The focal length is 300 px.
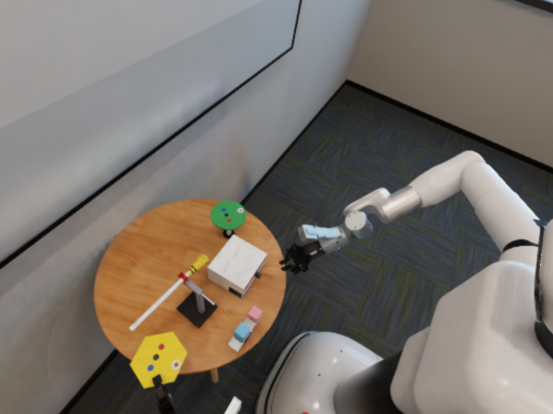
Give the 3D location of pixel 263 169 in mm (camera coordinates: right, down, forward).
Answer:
(-96, -272, 2174)

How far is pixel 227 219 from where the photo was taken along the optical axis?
101.5cm

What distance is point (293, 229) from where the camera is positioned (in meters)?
2.07

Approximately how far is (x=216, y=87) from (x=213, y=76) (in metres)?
0.06

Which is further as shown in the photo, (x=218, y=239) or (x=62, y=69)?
(x=218, y=239)

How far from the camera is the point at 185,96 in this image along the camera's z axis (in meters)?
0.95

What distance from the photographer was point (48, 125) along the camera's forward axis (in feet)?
2.02

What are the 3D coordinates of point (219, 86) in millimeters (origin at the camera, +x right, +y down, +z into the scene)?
(-208, -442, 1100)

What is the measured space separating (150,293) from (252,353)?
2.839 ft

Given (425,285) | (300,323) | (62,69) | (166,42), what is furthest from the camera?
(425,285)

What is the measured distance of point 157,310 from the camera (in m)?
0.89

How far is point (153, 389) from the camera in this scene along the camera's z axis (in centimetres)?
141.5

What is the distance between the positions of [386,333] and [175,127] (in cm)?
157.5

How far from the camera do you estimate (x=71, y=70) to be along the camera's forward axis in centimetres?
60.3

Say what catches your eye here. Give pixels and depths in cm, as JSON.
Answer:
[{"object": "disc", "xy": [227, 217], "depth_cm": 101.9}, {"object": "stand", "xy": [201, 307], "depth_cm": 84.3}, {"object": "cabinet", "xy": [229, 260], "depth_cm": 93.0}, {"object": "hexagon", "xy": [163, 346], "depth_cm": 73.4}, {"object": "broom", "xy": [194, 267], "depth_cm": 79.2}]

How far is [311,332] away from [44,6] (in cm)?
156.6

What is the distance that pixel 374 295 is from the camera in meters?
1.87

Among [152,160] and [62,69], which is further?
[152,160]
